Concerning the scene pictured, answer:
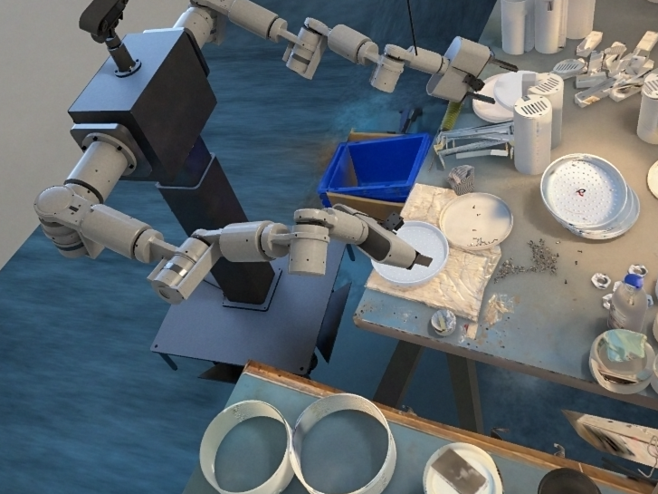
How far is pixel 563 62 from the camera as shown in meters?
1.677

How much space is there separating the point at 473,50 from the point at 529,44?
38.4 centimetres

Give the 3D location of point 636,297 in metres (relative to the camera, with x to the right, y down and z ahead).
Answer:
(0.543, 0.088, 1.114)

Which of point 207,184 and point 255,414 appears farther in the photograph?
point 207,184

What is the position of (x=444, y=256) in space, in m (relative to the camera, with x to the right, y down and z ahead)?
(0.258, 0.021, 1.389)

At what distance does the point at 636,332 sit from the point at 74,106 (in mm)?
1273

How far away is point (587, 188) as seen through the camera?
4.475 feet

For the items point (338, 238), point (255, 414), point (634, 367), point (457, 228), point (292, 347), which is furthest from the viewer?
point (292, 347)

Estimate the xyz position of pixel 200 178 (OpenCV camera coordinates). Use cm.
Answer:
(-35.0, -18.7, 165.6)

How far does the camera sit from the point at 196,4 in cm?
167.0

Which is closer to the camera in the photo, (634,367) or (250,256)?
(250,256)

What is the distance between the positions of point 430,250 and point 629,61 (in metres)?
0.753

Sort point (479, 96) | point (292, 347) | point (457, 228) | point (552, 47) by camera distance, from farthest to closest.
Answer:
1. point (292, 347)
2. point (552, 47)
3. point (479, 96)
4. point (457, 228)

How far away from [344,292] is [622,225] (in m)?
1.075

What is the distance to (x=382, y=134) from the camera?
2515 millimetres

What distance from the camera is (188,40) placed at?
1.508 meters

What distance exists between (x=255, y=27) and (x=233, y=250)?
809 mm

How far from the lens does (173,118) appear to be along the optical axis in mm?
1474

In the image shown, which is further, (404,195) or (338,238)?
(404,195)

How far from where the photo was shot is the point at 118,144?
1.348 meters

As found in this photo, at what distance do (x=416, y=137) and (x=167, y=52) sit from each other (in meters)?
1.213

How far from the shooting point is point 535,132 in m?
1.400

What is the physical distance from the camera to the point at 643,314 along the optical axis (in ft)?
3.763
